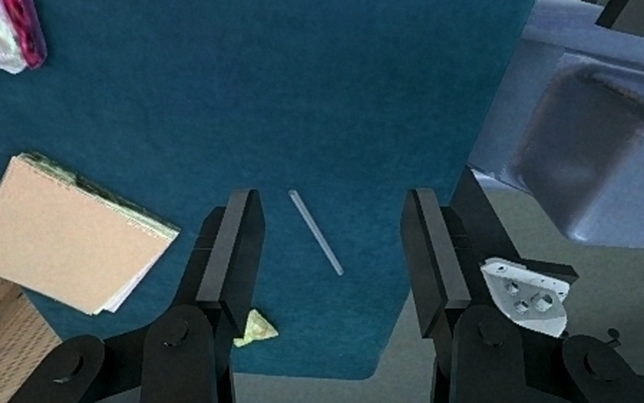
Can you tell if pixel <395, 95> is more than 9 inches away from the camera? Answer: yes
What is the depth value of the notebook at pixel <56, 167>? Round it. Spell it out. Answer: seventeen inches
How far is pixel <304, 273> from me, looking through this camera? Round it. Spell it out. Answer: twenty-two inches
Tell me the distance from the camera to pixel <202, 32>. Round it. Spell it out. Answer: twelve inches
Estimate how far from the lens pixel <135, 233> is. Round it. Spell it out. Answer: nineteen inches
